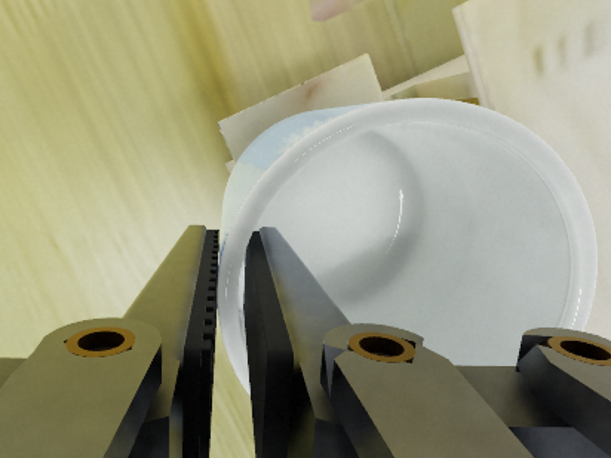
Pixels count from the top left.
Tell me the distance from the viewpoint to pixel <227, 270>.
roughly 9.4 centimetres

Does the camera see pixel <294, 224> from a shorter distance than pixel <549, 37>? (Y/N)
N

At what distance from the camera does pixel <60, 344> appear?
roughly 3.9 centimetres

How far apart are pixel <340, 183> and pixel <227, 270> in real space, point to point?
roughly 9.8 centimetres

